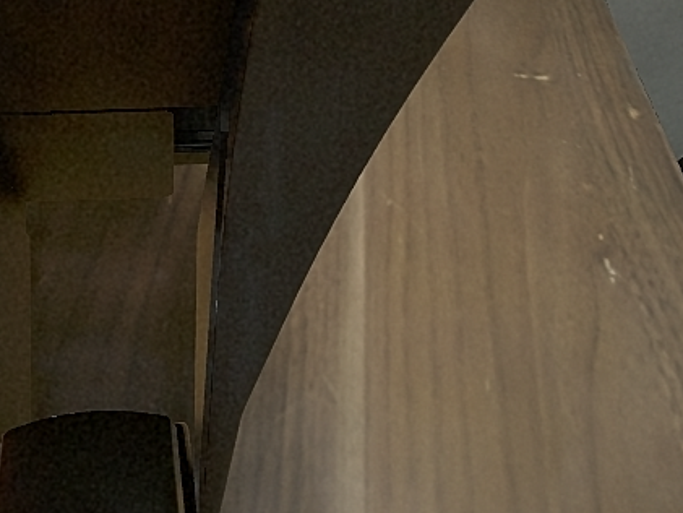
I'm trying to figure out if the point at (651, 129) or the point at (255, 65) is closer to the camera. Which?
a) the point at (255, 65)
b) the point at (651, 129)
a

I'm trying to figure out if the point at (362, 0) or the point at (656, 150) is closer to the camera. Which?
a) the point at (362, 0)
b) the point at (656, 150)
a

I'm trying to figure out if the point at (320, 198) or the point at (90, 320) is closer to the camera. Which?
a) the point at (320, 198)
b) the point at (90, 320)
a

For the log: distance between the point at (362, 0) and the point at (90, 320)?
a) 167 mm
b) 58 mm
c) 83 mm
d) 118 mm
d

Determine the distance from the point at (651, 129) to the point at (656, 150).
a) 22 mm
b) 11 mm
c) 47 mm
b

How far is the point at (380, 129) away from the point at (255, 65)?
a) 109 mm
b) 60 mm
c) 19 mm
d) 33 mm
c

please estimate depth for the point at (380, 129)
a) 102 mm
b) 164 mm
c) 64 mm
d) 40 mm
c

